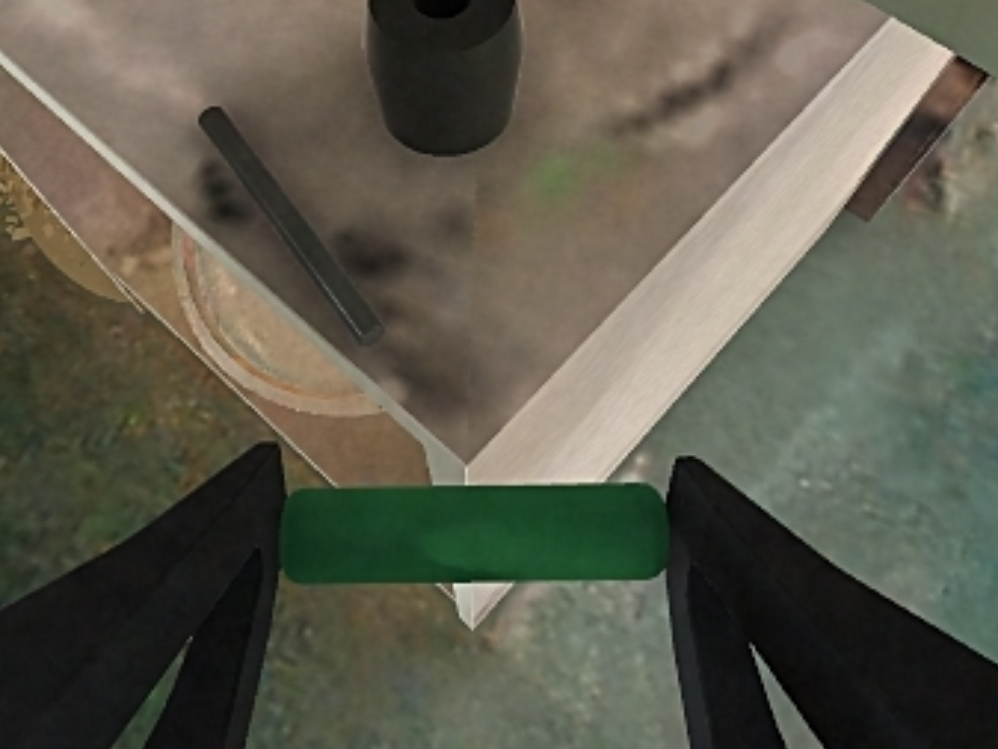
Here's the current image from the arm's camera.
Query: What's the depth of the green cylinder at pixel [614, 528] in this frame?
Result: Around 11.4 centimeters
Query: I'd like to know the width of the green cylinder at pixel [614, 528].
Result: Around 1.3 centimeters
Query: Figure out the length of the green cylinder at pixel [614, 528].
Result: Around 5.4 centimeters
